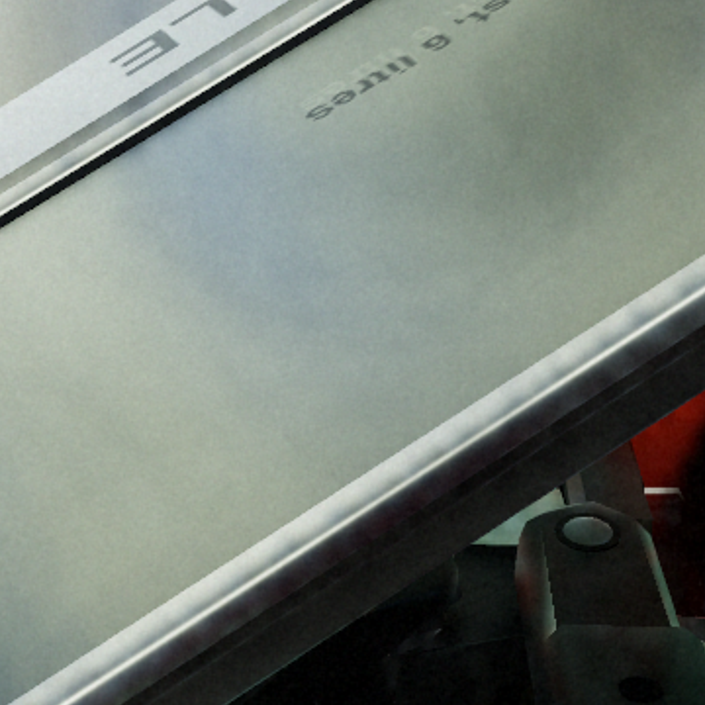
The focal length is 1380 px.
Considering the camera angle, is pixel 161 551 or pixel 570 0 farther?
pixel 570 0

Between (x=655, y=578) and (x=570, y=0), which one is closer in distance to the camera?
(x=570, y=0)

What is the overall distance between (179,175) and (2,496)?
0.028m

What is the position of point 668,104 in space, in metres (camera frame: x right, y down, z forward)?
(0.017, -0.014, 0.075)

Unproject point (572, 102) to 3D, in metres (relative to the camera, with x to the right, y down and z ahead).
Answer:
(0.013, -0.014, 0.079)

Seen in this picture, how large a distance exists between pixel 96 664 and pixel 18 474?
0.056ft

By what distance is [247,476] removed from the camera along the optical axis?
6.7 cm

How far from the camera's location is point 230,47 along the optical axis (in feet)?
0.345

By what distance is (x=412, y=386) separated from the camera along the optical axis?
67mm

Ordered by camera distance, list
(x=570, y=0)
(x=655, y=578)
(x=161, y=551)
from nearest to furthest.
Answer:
(x=161, y=551) → (x=570, y=0) → (x=655, y=578)

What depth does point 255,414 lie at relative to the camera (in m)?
0.071

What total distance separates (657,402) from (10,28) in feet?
0.260

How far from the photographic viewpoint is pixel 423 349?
6.8cm

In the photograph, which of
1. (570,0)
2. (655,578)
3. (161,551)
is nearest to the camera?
(161,551)

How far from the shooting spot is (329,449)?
0.217 ft

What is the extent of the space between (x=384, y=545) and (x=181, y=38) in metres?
0.055

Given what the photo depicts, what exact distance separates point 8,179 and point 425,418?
52mm

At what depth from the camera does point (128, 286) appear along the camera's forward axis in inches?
3.37

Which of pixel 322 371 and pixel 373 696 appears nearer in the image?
pixel 322 371

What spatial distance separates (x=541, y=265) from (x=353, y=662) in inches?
2.00

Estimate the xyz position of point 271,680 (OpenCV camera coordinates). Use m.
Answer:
(-0.006, 0.024, 0.102)

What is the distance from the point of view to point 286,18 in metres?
0.105

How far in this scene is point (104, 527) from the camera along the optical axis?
69 millimetres
